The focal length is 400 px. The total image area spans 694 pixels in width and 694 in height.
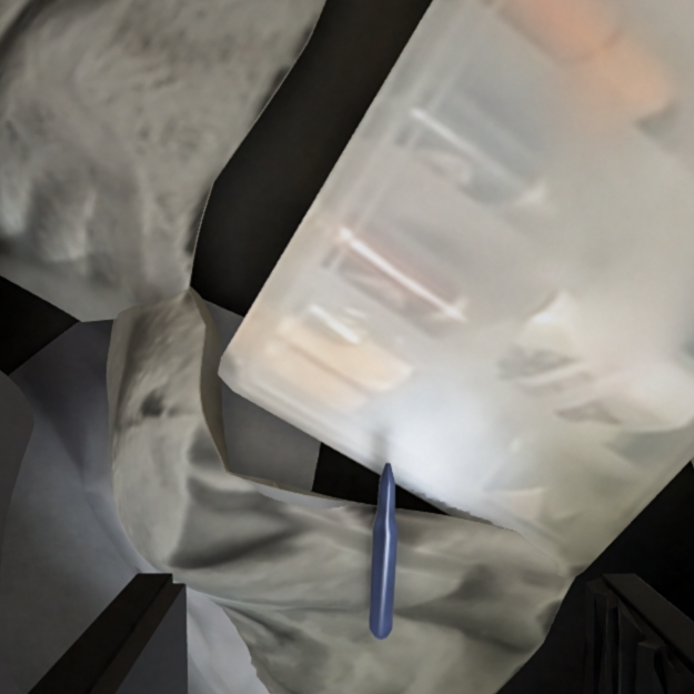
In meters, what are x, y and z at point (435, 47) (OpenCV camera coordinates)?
(0.028, -0.096, 0.126)

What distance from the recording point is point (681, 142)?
13.4 cm

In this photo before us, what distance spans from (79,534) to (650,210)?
0.303 metres

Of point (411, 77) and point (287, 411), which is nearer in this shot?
point (411, 77)

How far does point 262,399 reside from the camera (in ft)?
0.511

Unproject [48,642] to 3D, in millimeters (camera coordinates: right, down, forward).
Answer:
(-176, 174, 234)

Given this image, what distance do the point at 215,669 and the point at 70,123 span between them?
0.263 metres

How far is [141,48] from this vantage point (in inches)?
5.54

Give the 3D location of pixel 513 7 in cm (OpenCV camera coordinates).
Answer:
(5.2, -10.6, 12.3)

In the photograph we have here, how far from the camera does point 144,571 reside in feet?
0.677

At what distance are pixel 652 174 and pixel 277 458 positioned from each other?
17.5cm

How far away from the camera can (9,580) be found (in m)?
0.222

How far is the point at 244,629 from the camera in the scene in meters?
0.190

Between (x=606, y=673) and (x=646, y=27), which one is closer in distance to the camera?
(x=606, y=673)

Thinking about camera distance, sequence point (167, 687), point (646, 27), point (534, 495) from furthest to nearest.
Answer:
point (534, 495) > point (646, 27) > point (167, 687)

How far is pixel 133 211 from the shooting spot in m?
0.152

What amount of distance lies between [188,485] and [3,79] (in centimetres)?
16.0

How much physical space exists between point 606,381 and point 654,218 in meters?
0.062

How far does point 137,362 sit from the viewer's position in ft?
0.508

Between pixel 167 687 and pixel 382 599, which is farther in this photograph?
pixel 382 599

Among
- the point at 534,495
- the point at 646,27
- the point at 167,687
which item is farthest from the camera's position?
the point at 534,495

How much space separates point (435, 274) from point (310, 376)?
61 mm

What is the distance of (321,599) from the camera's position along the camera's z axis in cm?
16.4
